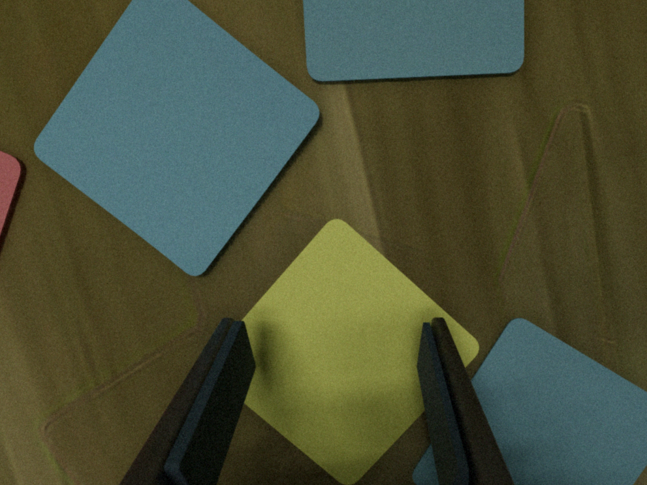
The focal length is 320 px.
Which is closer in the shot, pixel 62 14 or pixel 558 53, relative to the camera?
pixel 558 53

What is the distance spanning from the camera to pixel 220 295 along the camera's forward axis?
12.6 cm

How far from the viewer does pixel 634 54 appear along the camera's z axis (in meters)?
0.109

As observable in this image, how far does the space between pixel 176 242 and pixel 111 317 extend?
0.040 m

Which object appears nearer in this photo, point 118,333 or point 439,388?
point 439,388

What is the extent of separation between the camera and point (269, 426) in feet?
0.406

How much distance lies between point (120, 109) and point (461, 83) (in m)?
0.123

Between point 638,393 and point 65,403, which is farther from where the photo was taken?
point 65,403

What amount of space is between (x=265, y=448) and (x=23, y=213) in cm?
12.7

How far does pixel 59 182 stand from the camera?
0.435 feet

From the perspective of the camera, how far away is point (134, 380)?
0.130m

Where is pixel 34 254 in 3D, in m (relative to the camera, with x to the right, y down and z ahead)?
(-0.107, 0.006, 0.134)

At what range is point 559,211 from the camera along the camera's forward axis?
0.366 ft

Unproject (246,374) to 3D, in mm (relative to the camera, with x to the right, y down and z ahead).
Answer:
(-23, 42, 100)

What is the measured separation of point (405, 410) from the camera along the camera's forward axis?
116 mm

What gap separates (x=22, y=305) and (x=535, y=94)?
0.681 feet

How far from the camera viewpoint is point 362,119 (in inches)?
4.72

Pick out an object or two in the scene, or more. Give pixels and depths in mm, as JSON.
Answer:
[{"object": "blue card", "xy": [200, 119], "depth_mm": 125}]
